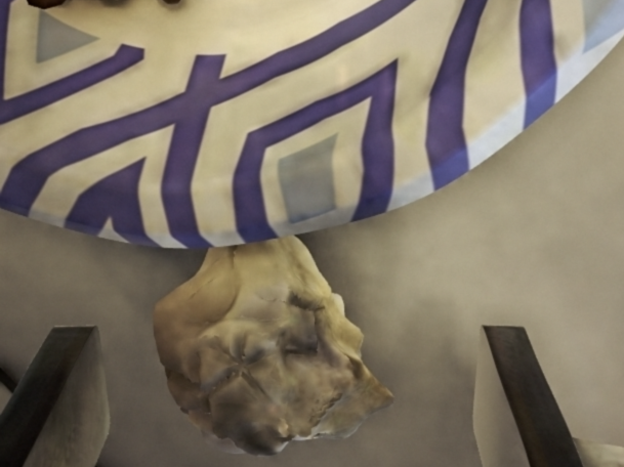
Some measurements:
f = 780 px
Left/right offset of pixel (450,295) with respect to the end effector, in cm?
right by 3.2 centimeters
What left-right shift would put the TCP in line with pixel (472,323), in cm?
right by 3.7 centimeters
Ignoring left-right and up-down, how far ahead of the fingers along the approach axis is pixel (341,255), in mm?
around 26 millimeters
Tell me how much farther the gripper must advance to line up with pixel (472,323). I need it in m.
around 0.023 meters
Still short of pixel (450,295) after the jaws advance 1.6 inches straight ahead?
no
